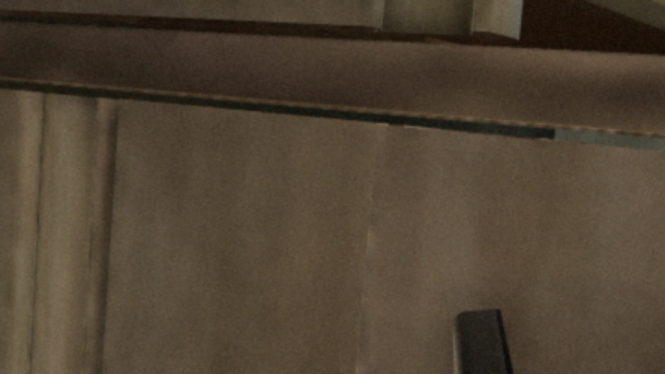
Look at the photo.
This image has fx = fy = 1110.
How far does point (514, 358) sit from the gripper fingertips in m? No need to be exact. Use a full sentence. The separation between the fingertips and point (514, 358) measures 0.02 m.
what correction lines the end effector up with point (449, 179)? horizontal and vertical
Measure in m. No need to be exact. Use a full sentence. To face point (449, 179) head-on, the hand should translate 0.02 m to the left and 0.02 m up.
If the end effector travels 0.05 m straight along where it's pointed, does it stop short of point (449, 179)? nope
